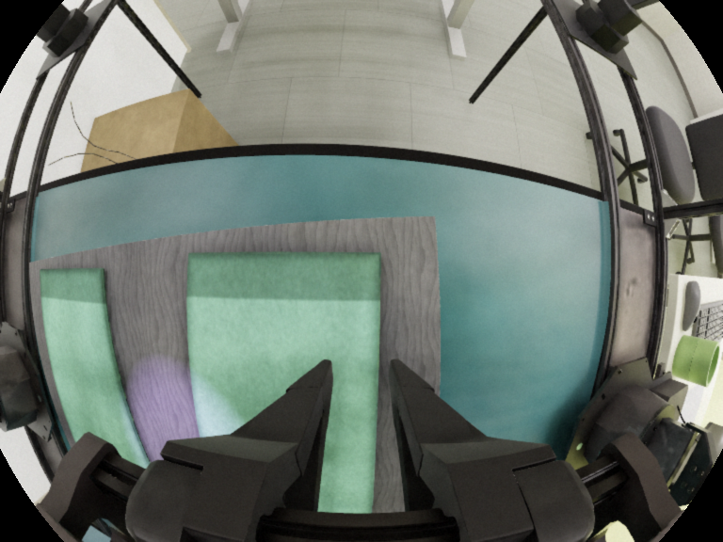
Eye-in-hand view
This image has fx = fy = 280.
**Lateral offset, tool tip to pixel (556, 287), in centimetres? A rough figure will do. Don't use digits.**
Twenty-two centimetres to the right.

**Lateral offset, tool tip to pixel (511, 422), in centimetres? A rough figure will do. Don't use digits.**
Seventeen centimetres to the right.

**Lateral offset, tool tip to pixel (147, 236), in centimetres? A rough figure will do. Don't use digits.**
Twenty-two centimetres to the left.

**in my own camera frame should I move up or down so I'm pointing straight at pixel (511, 422)**
Down.

**In the gripper's frame of reference, is pixel (147, 236) up or down from the jaws' axis, and how much, in centimetres? A rough figure will do. Don't use digits.**
Five centimetres up.

